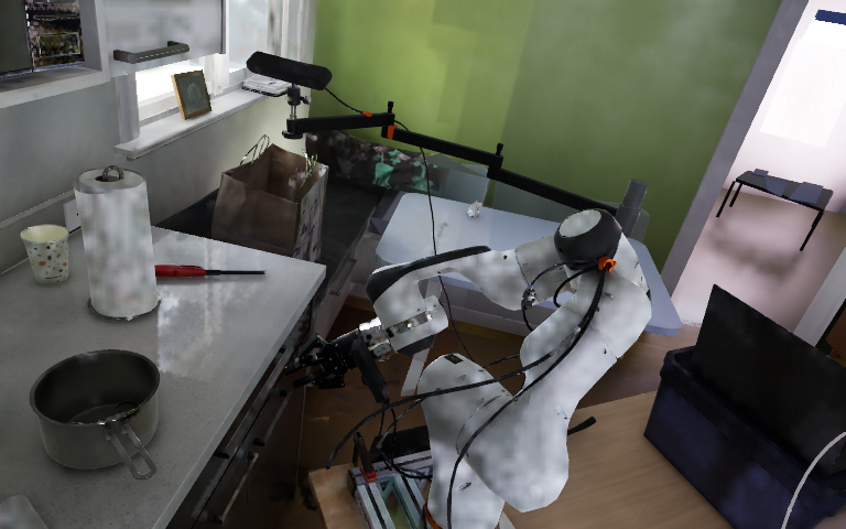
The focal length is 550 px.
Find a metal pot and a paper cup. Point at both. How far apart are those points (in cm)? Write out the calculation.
Metal pot: at (110, 384), depth ≈ 93.5 cm
Paper cup: at (54, 254), depth ≈ 117.0 cm
Offset across the image ≈ 34.0 cm
Depth offset = 117.0 − 93.5 = 23.5 cm
Straight-line distance = √(offset across the image² + depth offset²) = √(34.0² + 23.5²) = 41.3 cm
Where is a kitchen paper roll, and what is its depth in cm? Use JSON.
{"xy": [126, 237], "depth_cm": 106.9}
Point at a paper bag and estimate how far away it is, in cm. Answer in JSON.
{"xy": [271, 206], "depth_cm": 162.0}
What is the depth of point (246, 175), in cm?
179.3
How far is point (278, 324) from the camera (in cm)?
122.2
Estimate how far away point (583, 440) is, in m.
1.309
